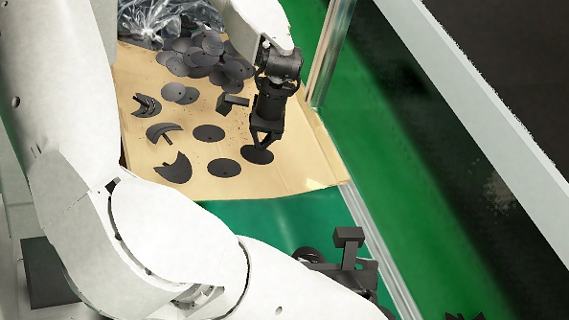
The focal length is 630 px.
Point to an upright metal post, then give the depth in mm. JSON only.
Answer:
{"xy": [320, 87], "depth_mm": 1425}

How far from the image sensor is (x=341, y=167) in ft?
4.416

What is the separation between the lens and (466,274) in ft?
4.105

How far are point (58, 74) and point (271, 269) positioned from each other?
282 mm

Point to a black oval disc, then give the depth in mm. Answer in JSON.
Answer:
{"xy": [250, 150], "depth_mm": 1306}

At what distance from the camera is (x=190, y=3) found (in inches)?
62.45

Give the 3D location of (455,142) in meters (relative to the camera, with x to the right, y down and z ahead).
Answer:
(0.412, -0.043, 1.532)

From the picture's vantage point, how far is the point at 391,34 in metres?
1.823

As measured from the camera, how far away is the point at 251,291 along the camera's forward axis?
0.627 m

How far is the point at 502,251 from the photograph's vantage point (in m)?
1.312

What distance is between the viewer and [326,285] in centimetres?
75.2

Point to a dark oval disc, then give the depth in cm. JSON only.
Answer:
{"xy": [214, 166], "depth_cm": 131.1}

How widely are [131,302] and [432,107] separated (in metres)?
1.220

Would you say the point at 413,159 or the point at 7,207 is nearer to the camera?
the point at 7,207

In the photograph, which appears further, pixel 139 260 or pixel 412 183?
pixel 412 183

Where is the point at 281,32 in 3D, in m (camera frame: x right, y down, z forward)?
(-0.006, -0.233, 1.147)

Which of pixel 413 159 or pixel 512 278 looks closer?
pixel 512 278

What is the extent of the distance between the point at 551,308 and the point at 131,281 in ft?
3.205

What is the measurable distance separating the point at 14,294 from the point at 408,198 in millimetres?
929

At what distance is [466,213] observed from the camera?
1.369 metres
